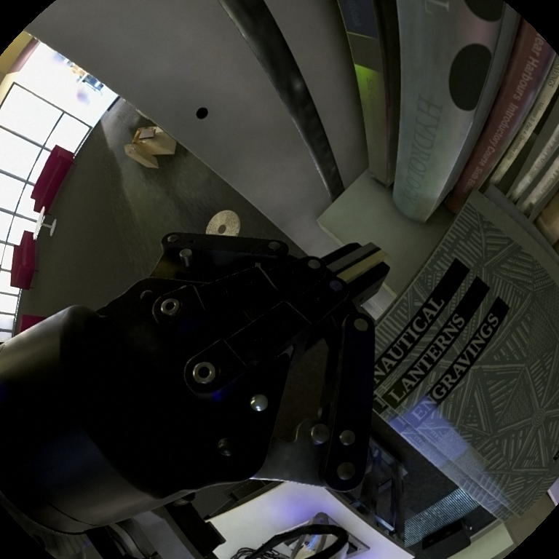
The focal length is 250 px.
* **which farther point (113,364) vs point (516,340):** point (516,340)
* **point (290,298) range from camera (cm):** 9.6
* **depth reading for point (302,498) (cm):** 58.2
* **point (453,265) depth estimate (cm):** 14.0
